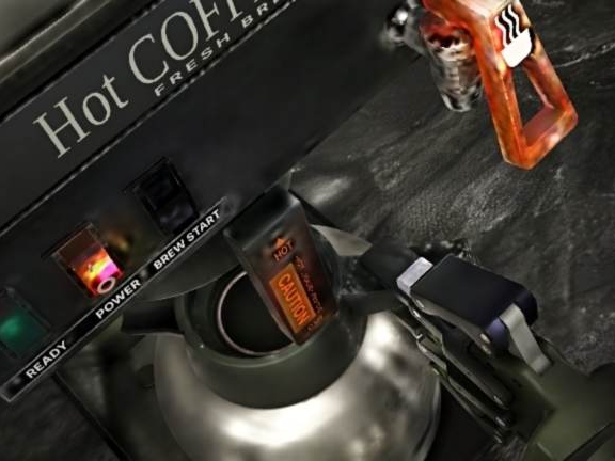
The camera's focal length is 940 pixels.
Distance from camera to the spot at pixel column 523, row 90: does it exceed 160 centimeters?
No.
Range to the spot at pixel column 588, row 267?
64.9 centimeters.
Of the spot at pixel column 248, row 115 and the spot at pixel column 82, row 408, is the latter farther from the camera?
Yes.
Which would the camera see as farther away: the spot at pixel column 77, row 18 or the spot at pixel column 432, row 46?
The spot at pixel column 432, row 46.
